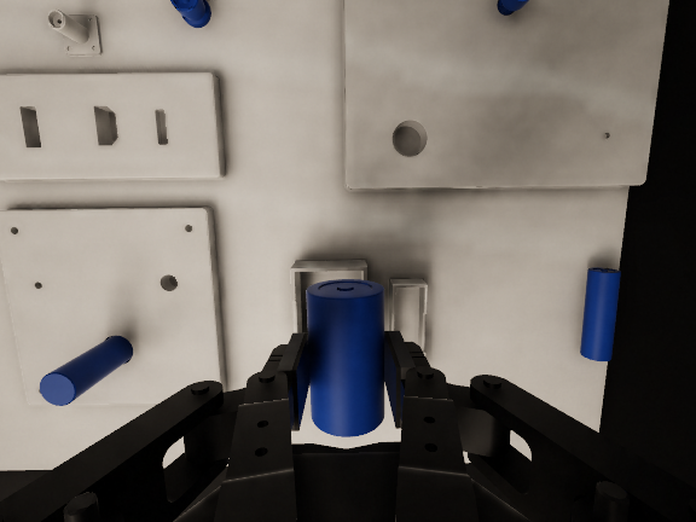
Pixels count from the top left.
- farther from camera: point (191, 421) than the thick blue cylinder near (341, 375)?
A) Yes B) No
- B)
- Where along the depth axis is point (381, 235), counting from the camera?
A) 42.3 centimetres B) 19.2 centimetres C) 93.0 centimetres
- B)
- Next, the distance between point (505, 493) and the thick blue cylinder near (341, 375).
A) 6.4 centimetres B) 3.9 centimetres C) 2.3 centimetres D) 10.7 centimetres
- A)
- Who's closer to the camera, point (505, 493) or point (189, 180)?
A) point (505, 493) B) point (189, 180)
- A)
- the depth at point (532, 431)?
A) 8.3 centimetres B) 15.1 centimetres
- A)
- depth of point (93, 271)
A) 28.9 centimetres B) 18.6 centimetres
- B)
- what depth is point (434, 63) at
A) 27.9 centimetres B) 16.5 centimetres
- B)
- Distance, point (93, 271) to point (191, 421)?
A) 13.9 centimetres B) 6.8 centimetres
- A)
